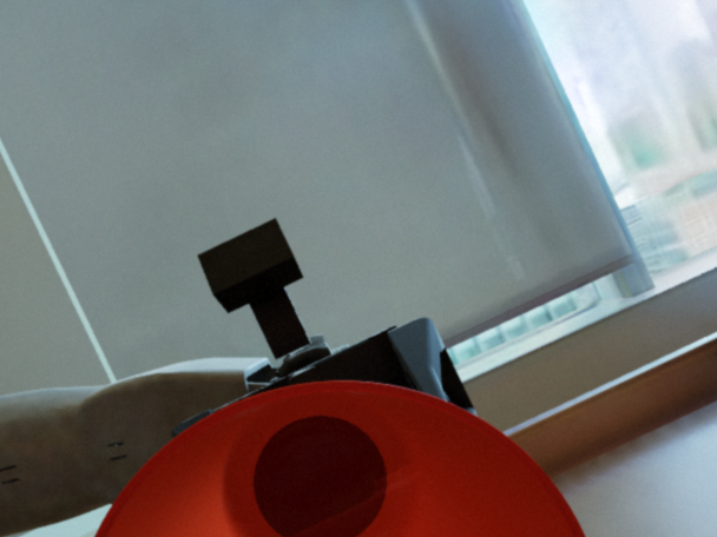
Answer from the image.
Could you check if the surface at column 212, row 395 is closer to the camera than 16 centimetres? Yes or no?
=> No.
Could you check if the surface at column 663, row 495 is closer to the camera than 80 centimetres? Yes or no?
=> Yes.
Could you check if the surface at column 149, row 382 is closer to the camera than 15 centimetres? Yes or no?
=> No.
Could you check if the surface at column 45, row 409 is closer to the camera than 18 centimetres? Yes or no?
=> No.
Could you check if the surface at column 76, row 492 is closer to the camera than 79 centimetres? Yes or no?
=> Yes.
